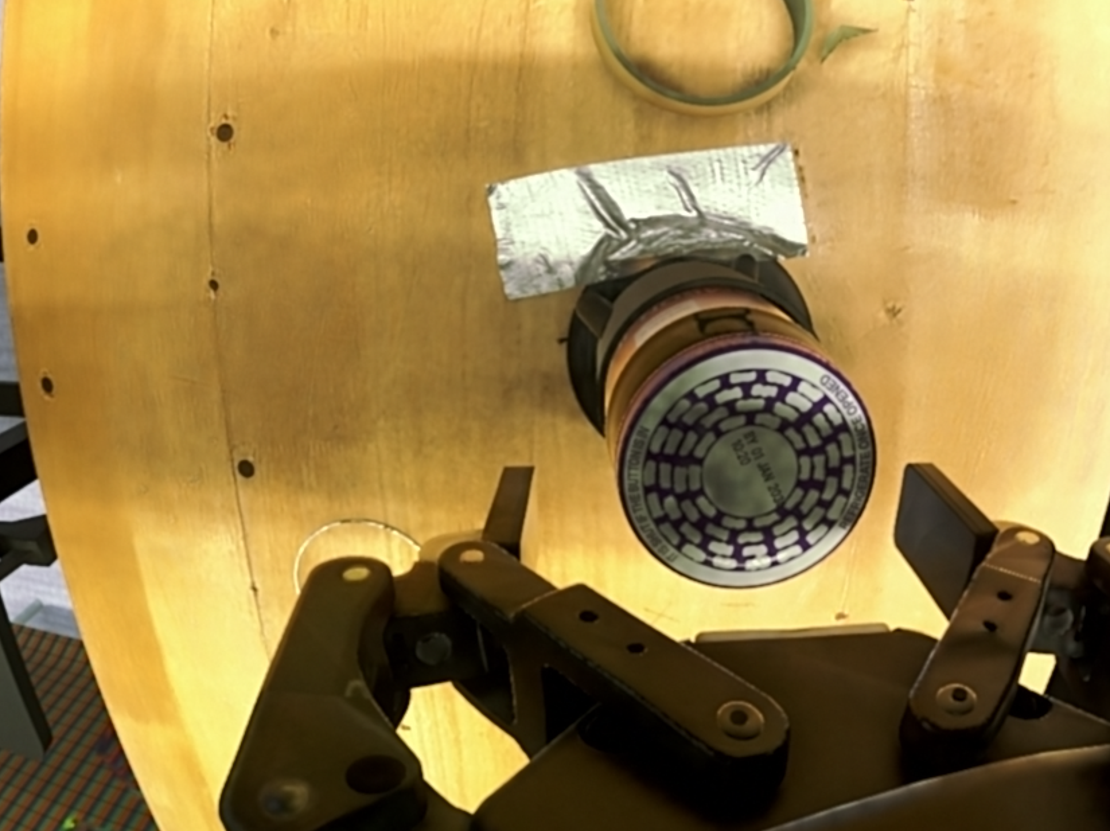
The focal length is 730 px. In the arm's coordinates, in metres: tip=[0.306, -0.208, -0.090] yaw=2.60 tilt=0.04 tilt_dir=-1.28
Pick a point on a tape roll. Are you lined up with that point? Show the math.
Tape roll: at (801, 14)
Where the gripper would land: (712, 475)
Gap right in the image ≈ 0.048 m
Gap up in the image ≈ 0.140 m
Image right, in the arm's axes = (cos(yaw), sin(yaw)) = (cos(2.60), sin(2.60)) = (-0.857, 0.516)
Image up, in the arm's axes = (-sin(yaw), cos(yaw)) = (-0.516, -0.857)
Move = gap right × image right + gap up × image up = 0.048 × (-0.857, 0.516) + 0.140 × (-0.516, -0.857) = (-0.113, -0.095) m
New position = tip + move = (0.306, -0.208) + (-0.113, -0.095) = (0.193, -0.303) m
Distance to move = √((-0.113)² + (-0.095)²) = 0.148 m
Lined up (within 0.02 m)? 0.148 ≥ 0.02, so no
